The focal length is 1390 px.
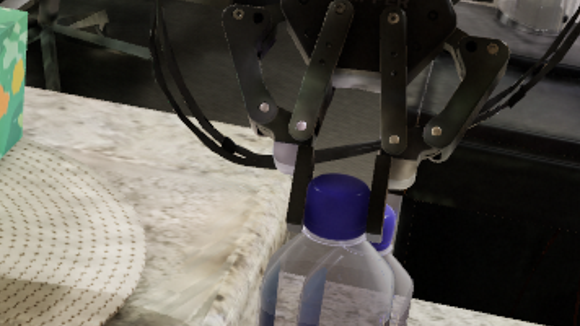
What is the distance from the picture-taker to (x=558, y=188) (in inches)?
71.54

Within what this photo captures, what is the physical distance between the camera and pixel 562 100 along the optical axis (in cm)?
190.8

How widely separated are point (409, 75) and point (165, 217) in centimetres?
29.8

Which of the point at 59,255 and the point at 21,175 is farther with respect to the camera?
the point at 21,175

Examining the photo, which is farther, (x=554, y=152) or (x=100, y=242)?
(x=554, y=152)

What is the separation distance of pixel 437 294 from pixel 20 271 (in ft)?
5.139

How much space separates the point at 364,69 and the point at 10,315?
25.2 centimetres

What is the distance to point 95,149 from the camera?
0.992 metres

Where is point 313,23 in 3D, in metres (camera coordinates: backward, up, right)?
(-0.650, 0.065, 0.011)

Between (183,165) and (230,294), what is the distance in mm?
185

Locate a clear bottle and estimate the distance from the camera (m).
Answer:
[339,299], 0.626 m

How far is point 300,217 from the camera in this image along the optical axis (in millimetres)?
629

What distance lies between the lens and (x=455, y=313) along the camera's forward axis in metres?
1.087

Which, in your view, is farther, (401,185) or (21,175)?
(21,175)

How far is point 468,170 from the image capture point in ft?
6.007

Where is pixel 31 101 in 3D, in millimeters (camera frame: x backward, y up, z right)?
(-1062, 47, -199)

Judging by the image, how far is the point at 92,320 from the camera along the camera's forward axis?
761mm

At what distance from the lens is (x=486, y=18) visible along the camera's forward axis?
6.921ft
